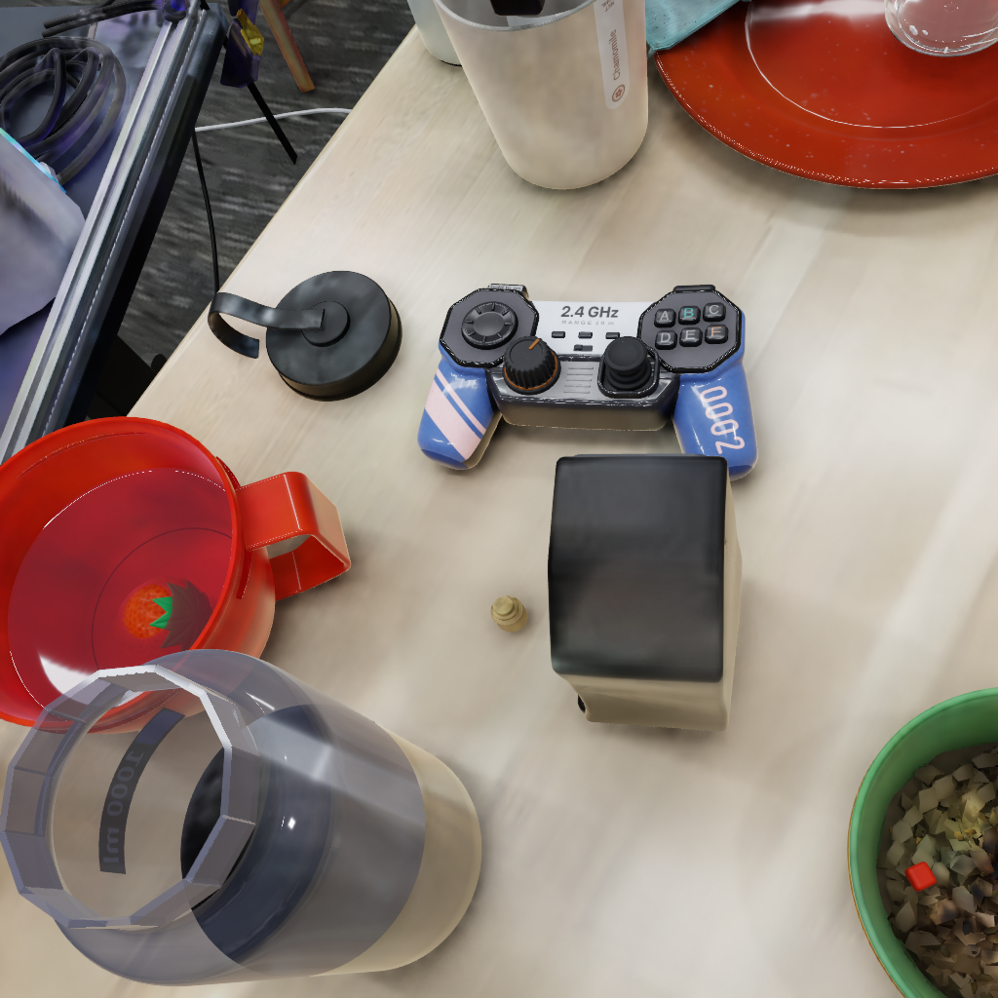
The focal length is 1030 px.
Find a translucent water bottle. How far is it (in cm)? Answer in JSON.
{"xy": [188, 859], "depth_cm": 36.3}
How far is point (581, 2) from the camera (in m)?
0.532
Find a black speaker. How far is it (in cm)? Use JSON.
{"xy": [635, 600], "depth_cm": 29.5}
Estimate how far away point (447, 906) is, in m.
0.386
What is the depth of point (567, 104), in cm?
48.3
